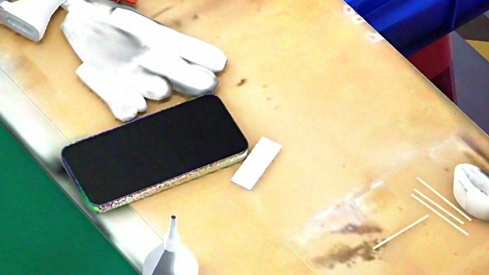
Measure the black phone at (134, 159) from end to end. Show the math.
Real size ~ 15.9 cm
Endpoints: (73, 183), (235, 121)
Size in the image = sqrt((235 - 73)**2 + (183 - 121)**2) = 173 px
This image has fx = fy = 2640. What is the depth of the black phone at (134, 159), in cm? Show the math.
Distance from the camera = focal length * real size / size in the image = 2640 * 15.9 / 173 = 242.6 cm
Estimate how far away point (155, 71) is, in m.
2.385
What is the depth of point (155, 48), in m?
2.401
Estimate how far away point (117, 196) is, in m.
2.300
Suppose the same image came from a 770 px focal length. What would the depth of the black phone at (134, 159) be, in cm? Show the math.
Distance from the camera = focal length * real size / size in the image = 770 * 15.9 / 173 = 70.8 cm
